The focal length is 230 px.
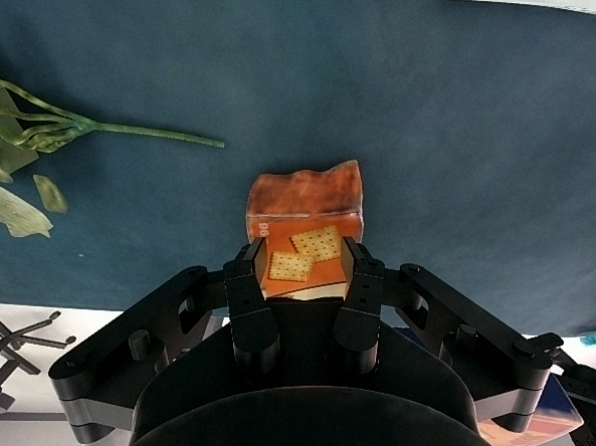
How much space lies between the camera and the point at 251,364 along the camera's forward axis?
5.7 centimetres

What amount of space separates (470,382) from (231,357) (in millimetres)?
67

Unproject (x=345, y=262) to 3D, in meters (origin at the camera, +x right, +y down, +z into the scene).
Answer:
(0.031, 0.025, 0.144)

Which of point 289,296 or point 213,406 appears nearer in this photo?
point 213,406

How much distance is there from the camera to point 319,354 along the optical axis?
0.065 meters

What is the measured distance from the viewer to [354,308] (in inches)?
2.90

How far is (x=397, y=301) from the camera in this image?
0.108 metres

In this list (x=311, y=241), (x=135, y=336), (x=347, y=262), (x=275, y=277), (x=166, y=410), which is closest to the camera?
(x=166, y=410)

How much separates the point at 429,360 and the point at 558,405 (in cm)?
12.6

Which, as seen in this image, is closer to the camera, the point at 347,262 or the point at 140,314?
the point at 140,314

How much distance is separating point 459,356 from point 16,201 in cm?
26.2

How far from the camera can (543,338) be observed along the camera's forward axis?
0.671 feet

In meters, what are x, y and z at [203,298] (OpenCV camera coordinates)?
(-0.044, 0.036, 0.109)

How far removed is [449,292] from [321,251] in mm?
100

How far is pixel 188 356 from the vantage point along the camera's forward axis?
66 millimetres

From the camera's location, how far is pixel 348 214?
15.6 cm

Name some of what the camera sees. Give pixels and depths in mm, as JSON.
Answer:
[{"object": "pink artificial flower bouquet", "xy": [3, 124], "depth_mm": 160}]

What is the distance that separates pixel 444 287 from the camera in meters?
0.092
